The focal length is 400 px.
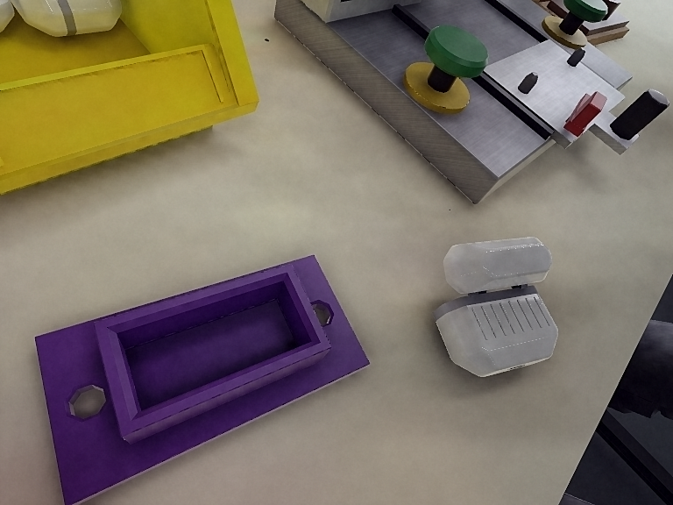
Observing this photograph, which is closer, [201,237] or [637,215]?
[201,237]

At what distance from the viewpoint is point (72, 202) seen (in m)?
0.163

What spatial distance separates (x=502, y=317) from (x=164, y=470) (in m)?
0.137

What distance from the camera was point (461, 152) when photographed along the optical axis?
22.0 centimetres

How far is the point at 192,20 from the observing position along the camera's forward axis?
0.175 m

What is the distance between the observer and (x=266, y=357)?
0.147m

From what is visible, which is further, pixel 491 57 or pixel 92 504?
pixel 491 57

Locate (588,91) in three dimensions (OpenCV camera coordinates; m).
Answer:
(0.181, -0.115, 0.285)

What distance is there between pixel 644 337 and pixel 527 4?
0.372m

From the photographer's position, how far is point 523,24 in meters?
0.324

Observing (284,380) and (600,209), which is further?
(600,209)

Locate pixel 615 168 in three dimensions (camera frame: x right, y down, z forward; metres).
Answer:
(0.210, -0.063, 0.299)

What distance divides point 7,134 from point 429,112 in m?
0.192

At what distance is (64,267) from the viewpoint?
0.486 feet

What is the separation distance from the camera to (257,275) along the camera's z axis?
0.468ft

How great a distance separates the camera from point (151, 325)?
0.419 feet

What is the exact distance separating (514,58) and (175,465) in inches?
12.24
